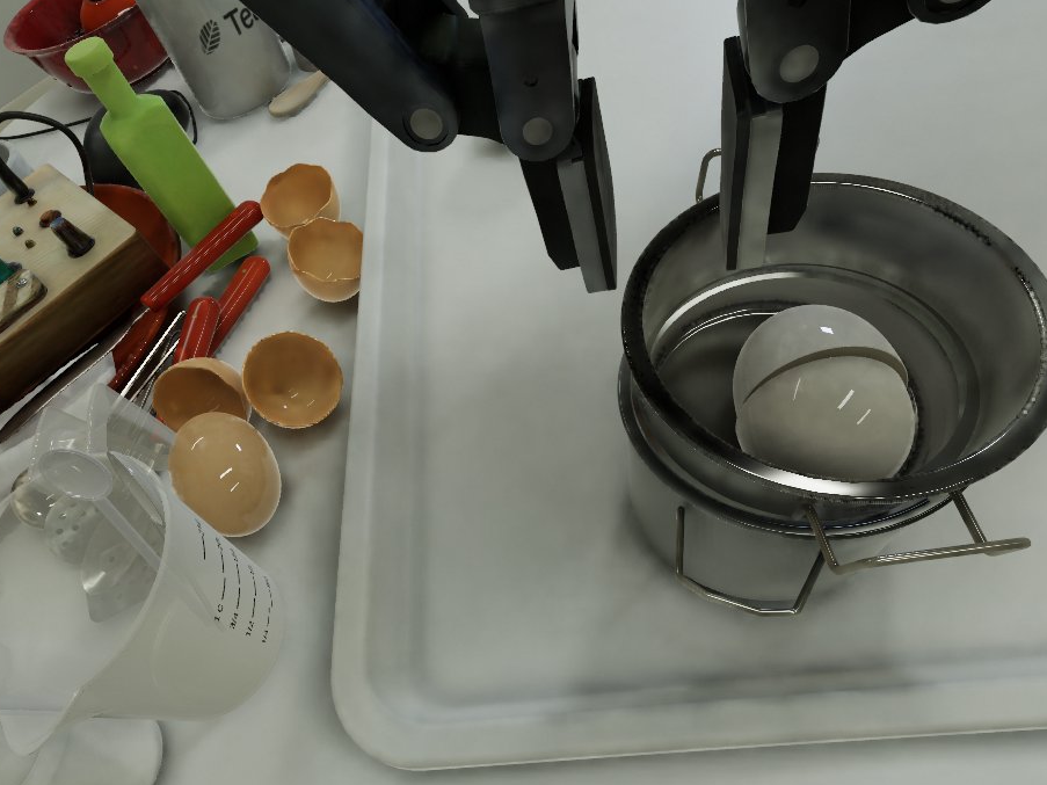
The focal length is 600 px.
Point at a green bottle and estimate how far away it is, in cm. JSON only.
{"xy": [140, 126], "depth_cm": 30.9}
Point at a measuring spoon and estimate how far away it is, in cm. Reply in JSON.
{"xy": [136, 487], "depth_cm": 20.3}
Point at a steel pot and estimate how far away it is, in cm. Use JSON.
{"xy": [755, 571], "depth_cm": 18.4}
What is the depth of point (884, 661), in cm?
19.1
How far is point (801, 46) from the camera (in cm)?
8.6
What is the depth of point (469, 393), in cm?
28.2
